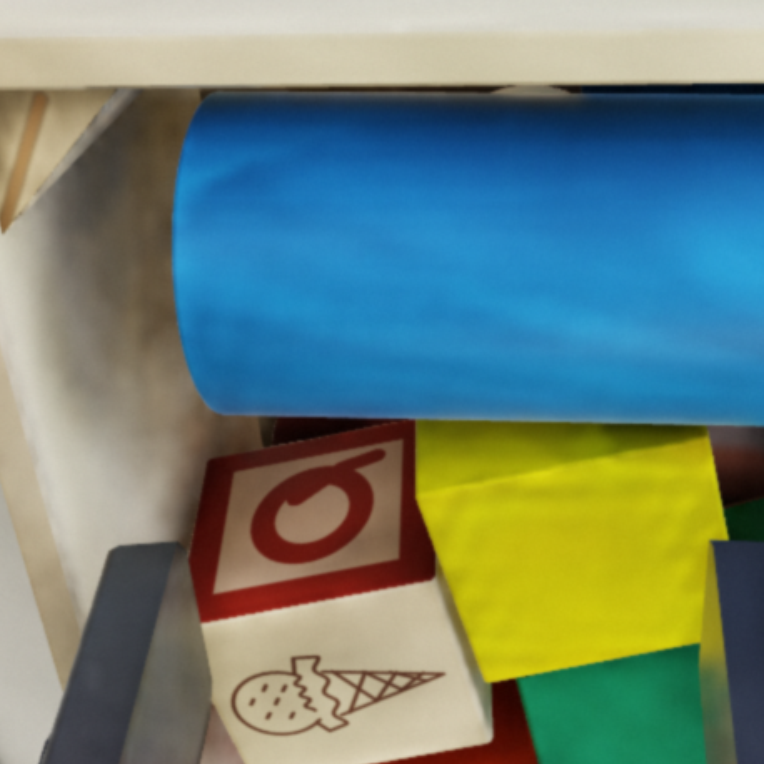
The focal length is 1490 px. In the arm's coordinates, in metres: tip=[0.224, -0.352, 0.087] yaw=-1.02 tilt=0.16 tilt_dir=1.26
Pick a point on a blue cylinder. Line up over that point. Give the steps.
Blue cylinder: at (649, 209)
Spot straight below the gripper: (471, 536)
Offset right in the image ~ 0.017 m
Offset up in the image ~ 0.039 m
Image right, in the arm's axes = (cos(yaw), sin(yaw)) = (cos(-1.02), sin(-1.02)) = (0.523, -0.852)
Image up, in the arm's axes = (-sin(yaw), cos(yaw)) = (0.852, 0.523)
Move = offset right * image right + offset up * image up = 0.017 * (0.523, -0.852) + 0.039 * (0.852, 0.523) = (0.042, 0.006) m
Target = tip + move = (0.224, -0.352) + (0.042, 0.006) = (0.266, -0.346) m
Length of the move = sqrt(0.042**2 + 0.006**2) = 0.042 m
Already lined up (within 0.02 m)? 0.042 >= 0.02, so no
